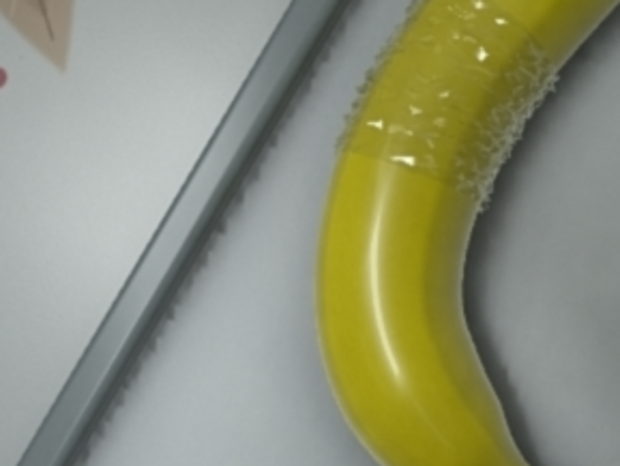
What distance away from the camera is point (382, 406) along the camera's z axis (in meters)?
0.257

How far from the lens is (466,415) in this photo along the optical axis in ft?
0.846

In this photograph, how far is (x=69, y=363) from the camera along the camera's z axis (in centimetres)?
30.0

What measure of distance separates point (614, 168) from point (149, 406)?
128 millimetres

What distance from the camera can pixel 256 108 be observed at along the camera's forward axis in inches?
11.66

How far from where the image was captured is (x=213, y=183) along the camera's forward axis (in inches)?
11.67

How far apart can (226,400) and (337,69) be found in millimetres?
87

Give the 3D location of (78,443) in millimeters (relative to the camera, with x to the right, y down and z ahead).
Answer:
(-58, 53, 300)

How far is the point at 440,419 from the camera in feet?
0.841

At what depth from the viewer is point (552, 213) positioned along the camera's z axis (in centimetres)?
29.3

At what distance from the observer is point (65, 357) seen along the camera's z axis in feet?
0.986

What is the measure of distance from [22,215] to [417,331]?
0.111m

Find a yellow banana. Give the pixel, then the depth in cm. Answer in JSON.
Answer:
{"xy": [485, 74], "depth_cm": 25.8}

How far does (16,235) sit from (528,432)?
0.445 feet

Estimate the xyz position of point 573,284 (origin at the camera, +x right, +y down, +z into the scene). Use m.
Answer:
(0.062, 0.012, 0.291)
